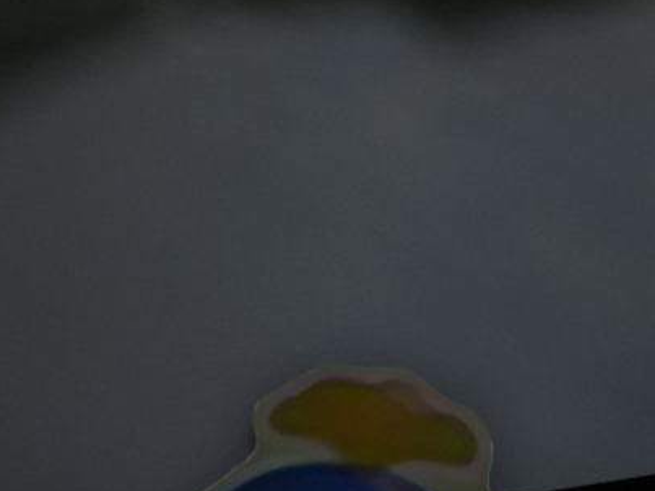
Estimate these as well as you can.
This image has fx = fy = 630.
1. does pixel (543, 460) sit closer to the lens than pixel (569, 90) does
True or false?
true
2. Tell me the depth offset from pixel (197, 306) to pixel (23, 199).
The depth gap between pixel (197, 306) and the farther pixel (23, 199) is 2.3 cm.
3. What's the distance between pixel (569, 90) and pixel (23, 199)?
Between pixel (569, 90) and pixel (23, 199), the distance is 16.0 cm.
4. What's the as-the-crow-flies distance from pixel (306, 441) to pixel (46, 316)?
From pixel (306, 441) to pixel (46, 316) it is 6.4 cm.
